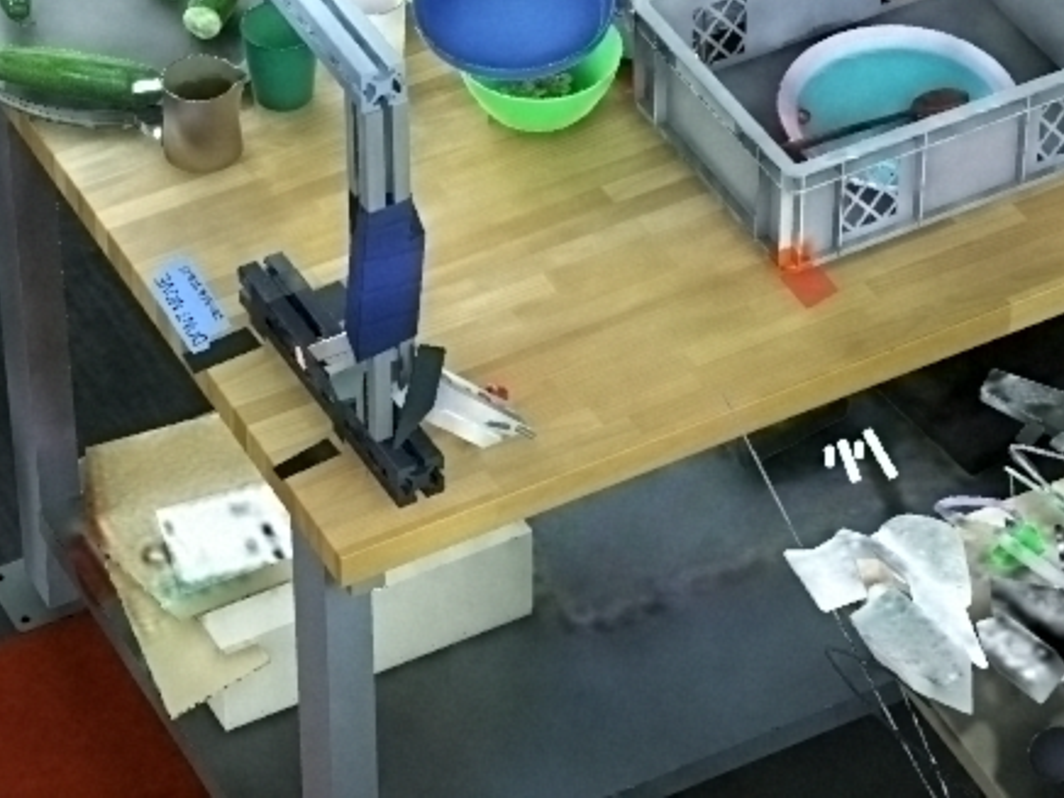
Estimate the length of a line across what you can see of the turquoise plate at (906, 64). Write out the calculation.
Physical span ≈ 20.3 cm
Opposite edges: (778, 94), (980, 50)
Span in the image = √((980 − 778)² + (94 − 50)²) = 207 px
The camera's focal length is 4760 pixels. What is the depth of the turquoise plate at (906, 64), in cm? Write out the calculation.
Distance from the camera = focal length × physical span / span in the image = 4760 × 20.3 / 207 = 466.8 cm
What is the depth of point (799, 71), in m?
4.449
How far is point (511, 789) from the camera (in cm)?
459.5
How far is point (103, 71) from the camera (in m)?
4.430
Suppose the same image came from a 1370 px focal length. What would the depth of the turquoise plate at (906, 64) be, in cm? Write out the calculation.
Distance from the camera = focal length × physical span / span in the image = 1370 × 20.3 / 207 = 134.4 cm
